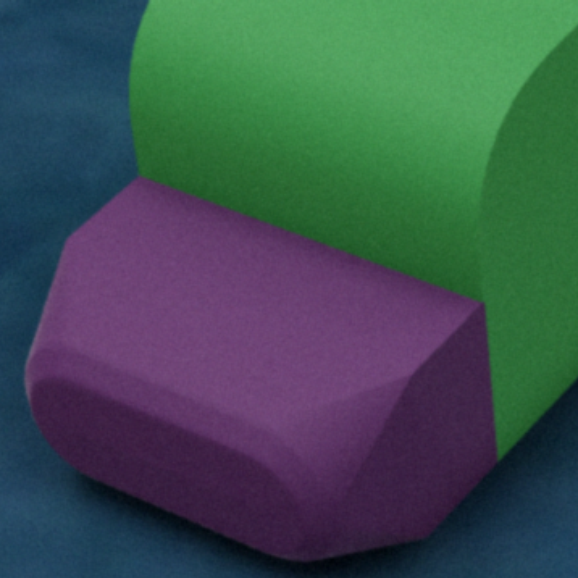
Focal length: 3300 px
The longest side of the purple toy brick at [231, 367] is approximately 7.0 cm.
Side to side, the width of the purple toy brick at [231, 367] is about 4.6 cm.
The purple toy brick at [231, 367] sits 47.5 cm from the camera.
